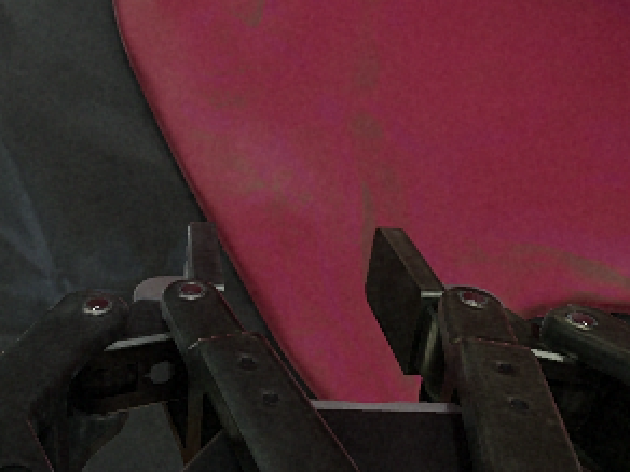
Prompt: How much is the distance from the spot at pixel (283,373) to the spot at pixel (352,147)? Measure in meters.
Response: 0.241 m

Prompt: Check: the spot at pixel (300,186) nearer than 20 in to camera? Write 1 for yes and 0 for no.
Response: 1

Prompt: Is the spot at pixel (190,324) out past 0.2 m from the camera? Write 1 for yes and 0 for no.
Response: 0

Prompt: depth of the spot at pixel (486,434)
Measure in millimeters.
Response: 90 mm

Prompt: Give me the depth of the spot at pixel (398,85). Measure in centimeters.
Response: 32.0 cm

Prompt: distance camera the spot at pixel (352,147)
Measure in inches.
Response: 12.8 in

